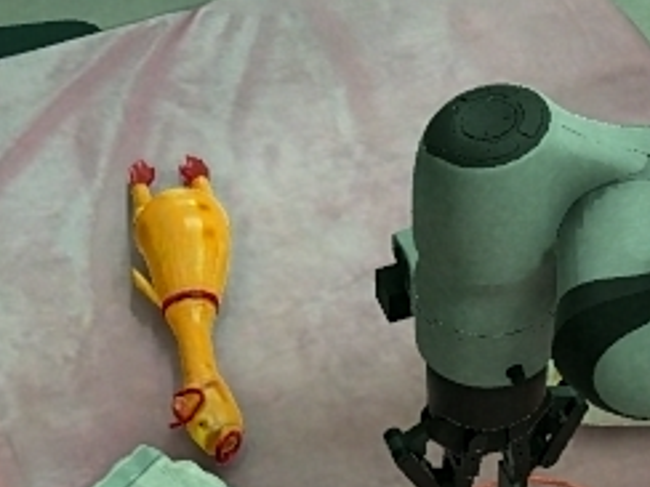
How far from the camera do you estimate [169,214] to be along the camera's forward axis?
1.850 meters

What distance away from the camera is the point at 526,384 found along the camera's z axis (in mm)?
1419

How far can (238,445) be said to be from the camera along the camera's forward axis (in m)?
1.743

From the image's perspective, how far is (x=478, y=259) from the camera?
1.325m

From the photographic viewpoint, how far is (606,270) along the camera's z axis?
1271mm

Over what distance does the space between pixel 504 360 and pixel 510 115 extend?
160 mm

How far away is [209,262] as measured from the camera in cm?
183.8

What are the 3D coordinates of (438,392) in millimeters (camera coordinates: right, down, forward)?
(69, 91, 1437)

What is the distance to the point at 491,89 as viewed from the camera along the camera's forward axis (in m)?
1.326

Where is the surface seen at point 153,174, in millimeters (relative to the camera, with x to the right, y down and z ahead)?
(-141, -57, 1952)

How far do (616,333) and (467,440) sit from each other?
0.785 ft

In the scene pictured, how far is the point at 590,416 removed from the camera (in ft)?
5.702

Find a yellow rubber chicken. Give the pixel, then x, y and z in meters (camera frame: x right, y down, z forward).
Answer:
(187,256), at (-0.106, 0.010, 1.834)

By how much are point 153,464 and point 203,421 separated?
48mm
